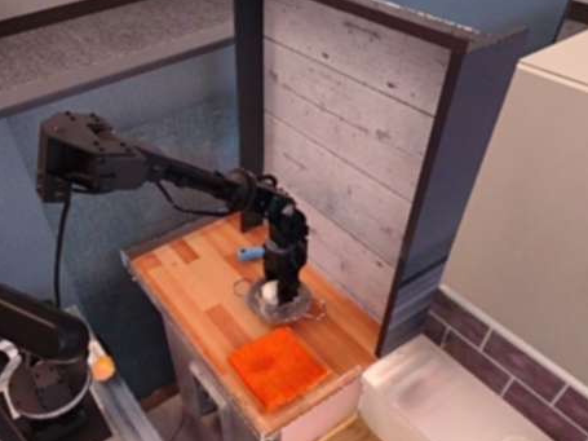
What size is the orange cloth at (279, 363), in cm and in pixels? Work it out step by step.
Physical size: about 10.4 cm
Edge pixels: (246, 387), (305, 346)
Size in pixels = sqrt((305 - 246)^2 + (387 - 346)^2) = 72 px
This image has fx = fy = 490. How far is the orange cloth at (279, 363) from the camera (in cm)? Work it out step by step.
Depth = focal length * physical size / size in pixels = 490 * 10.4 / 72 = 70.8 cm
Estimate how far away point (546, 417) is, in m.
0.594
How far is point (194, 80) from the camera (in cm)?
80.8
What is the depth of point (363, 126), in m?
0.590
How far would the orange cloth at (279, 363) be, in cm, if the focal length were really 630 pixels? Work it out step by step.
Depth = focal length * physical size / size in pixels = 630 * 10.4 / 72 = 91.0 cm
